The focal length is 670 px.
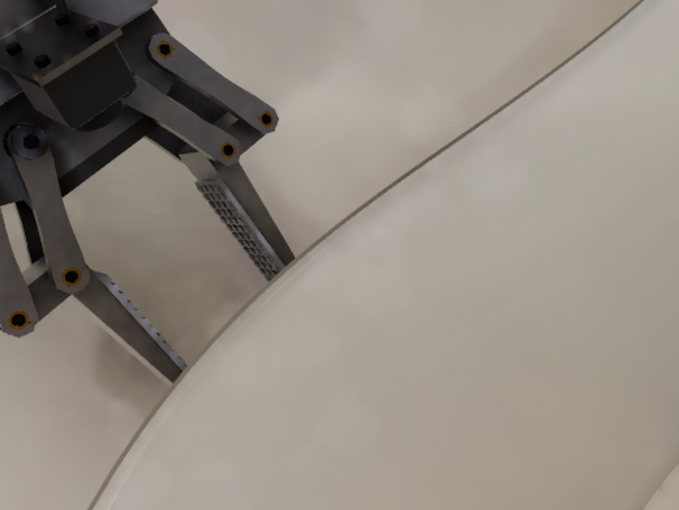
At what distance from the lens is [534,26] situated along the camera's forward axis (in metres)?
0.42

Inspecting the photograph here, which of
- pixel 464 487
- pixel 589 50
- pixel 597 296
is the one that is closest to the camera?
pixel 464 487

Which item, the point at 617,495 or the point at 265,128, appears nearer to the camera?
the point at 617,495

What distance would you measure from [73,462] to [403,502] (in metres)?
0.15

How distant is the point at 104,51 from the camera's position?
189mm

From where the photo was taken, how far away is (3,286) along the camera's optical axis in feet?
0.69

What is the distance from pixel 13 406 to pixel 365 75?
243mm

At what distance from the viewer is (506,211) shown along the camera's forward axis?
0.826 feet

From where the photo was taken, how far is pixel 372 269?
0.23 metres

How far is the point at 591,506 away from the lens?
209 millimetres

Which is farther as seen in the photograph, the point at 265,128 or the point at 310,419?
the point at 265,128

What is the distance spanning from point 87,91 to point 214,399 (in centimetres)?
9.6

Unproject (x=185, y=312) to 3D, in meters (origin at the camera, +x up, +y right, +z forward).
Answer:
(-0.026, -0.070, 0.311)

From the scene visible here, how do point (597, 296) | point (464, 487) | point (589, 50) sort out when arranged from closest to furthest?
1. point (464, 487)
2. point (597, 296)
3. point (589, 50)

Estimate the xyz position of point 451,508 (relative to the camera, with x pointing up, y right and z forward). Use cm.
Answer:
(-7.7, 3.4, 20.3)

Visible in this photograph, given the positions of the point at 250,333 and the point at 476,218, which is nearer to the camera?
the point at 250,333

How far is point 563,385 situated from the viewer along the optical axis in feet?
0.74

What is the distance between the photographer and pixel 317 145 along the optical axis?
1.177ft

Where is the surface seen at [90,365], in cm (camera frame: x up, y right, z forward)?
(-4.8, -10.7, 29.5)

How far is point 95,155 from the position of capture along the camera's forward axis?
229mm

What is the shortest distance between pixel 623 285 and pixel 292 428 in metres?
0.13

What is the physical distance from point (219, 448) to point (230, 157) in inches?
4.16

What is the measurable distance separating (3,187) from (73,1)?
2.41 inches
